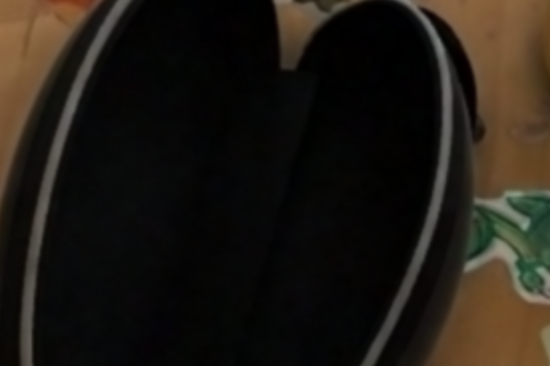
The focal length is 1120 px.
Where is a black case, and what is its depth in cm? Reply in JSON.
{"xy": [244, 347], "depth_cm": 31.9}
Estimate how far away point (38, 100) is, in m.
0.276
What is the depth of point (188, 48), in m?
0.342
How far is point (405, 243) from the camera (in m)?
0.328
